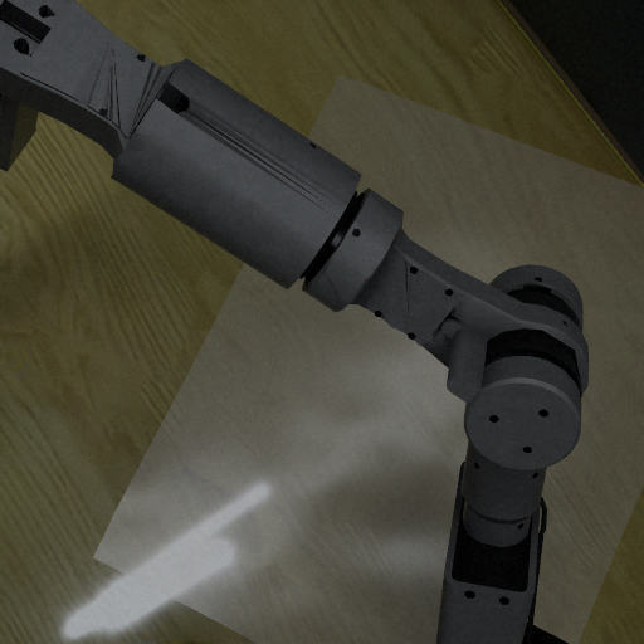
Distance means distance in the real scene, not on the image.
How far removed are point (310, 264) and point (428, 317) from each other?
5.6 cm

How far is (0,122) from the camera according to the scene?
1.683 ft

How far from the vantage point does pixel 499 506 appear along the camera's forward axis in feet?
1.854

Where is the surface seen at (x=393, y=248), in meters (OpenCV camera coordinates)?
(0.029, -0.030, 0.468)

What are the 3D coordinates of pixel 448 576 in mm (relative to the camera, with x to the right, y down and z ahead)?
(62, 124, 565)

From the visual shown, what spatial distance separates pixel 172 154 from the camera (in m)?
0.445

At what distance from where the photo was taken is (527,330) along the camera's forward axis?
1.575 feet

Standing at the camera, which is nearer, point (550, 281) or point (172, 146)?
point (172, 146)

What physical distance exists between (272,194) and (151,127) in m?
0.052

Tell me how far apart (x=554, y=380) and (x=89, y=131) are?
0.686 feet

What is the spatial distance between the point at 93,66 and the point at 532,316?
0.203 metres

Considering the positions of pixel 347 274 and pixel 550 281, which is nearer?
pixel 347 274

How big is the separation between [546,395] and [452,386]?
37mm

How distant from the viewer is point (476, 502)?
1.876 feet

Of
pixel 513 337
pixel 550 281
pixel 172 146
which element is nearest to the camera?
pixel 172 146

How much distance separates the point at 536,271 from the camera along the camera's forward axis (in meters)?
0.518

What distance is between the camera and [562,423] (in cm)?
45.5

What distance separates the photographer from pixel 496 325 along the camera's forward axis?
1.573ft

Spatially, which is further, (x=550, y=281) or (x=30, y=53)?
(x=550, y=281)

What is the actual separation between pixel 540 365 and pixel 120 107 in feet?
0.633

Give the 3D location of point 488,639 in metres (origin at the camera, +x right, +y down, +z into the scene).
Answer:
(0.083, 0.158, 0.576)

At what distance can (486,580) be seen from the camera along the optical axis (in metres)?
0.564

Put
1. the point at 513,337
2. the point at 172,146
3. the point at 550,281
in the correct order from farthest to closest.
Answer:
the point at 550,281
the point at 513,337
the point at 172,146
